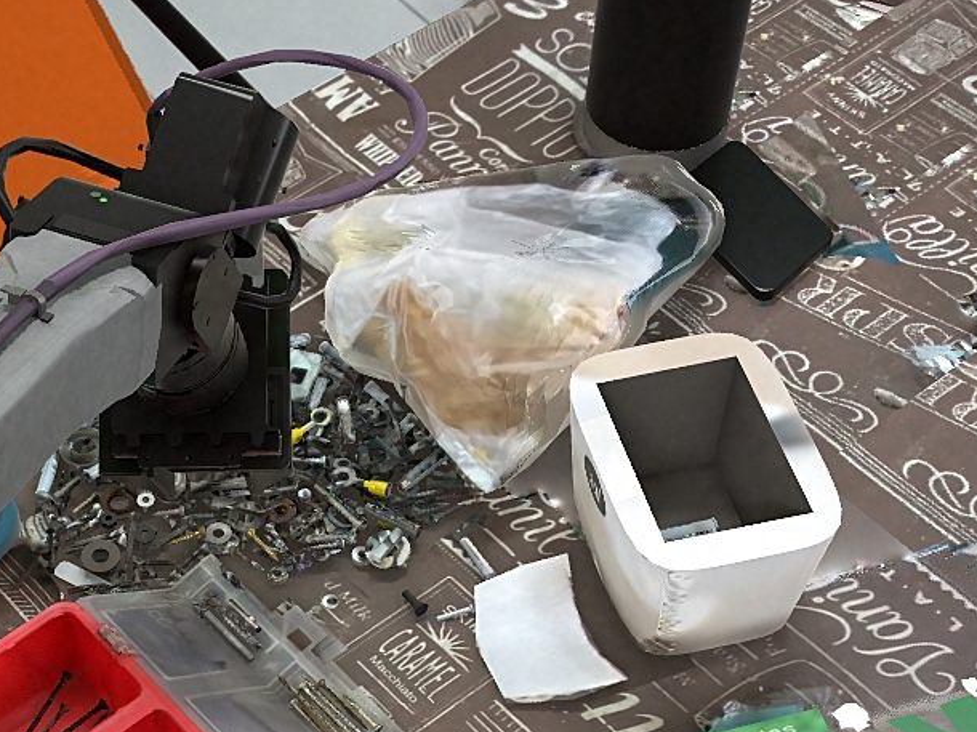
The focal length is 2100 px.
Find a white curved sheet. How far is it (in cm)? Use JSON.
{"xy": [543, 659], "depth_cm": 111.3}
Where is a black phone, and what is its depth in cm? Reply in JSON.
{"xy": [766, 241], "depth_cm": 128.8}
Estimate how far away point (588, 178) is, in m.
1.239
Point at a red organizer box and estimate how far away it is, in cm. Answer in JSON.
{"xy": [130, 646], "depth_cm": 108.0}
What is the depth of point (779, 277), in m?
1.268
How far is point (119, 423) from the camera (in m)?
0.999
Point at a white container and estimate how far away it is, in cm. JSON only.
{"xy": [636, 454], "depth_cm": 116.6}
